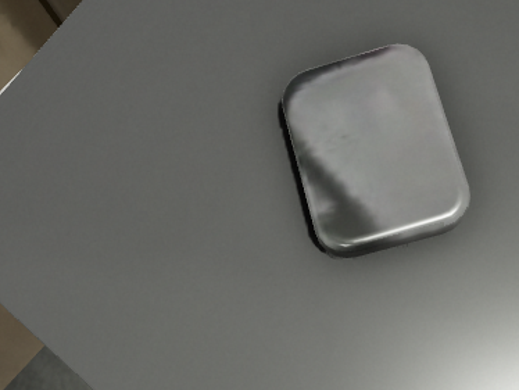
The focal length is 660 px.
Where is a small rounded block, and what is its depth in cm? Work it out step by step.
Location: (353, 153)
Endpoints: (350, 57), (401, 245)
Apparent size = sqrt((401 - 350)^2 + (245 - 57)^2) = 195 px
True size: about 4.2 cm
Depth = focal length * true size / apparent size = 660 * 4.2 / 195 = 14.2 cm
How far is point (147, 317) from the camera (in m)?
0.144
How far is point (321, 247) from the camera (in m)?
0.141
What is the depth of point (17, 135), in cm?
15.9
